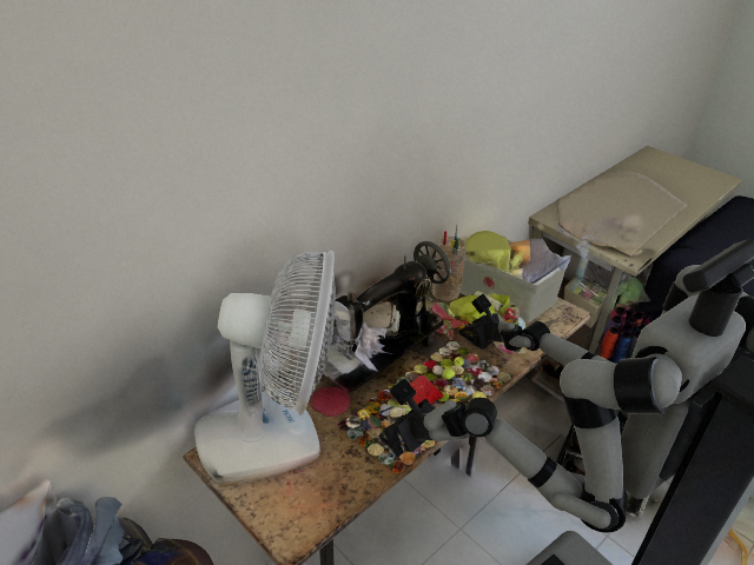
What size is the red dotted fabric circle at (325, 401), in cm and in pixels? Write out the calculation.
Real span ~ 10.0 cm
Endpoints: (311, 401), (349, 401)
Span in the image = 349 - 311 = 38 px
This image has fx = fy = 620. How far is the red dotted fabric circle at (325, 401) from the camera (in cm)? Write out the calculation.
Depth = focal length * real span / span in the image = 620 * 10.0 / 38 = 163.2 cm
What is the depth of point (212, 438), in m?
1.459
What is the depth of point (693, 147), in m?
3.040
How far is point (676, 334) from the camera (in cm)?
108.8
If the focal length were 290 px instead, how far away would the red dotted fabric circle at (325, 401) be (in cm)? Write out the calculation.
Depth = focal length * real span / span in the image = 290 * 10.0 / 38 = 76.3 cm
